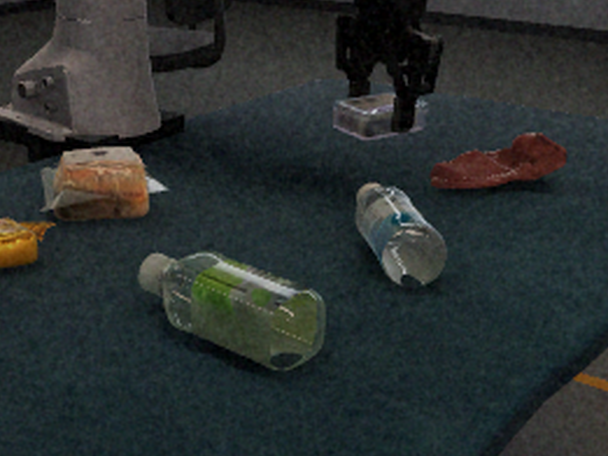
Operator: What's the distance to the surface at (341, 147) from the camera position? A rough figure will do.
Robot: 123 centimetres.
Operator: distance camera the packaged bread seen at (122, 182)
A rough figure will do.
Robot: 96 centimetres.
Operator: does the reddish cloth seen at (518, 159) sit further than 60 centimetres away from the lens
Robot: Yes.
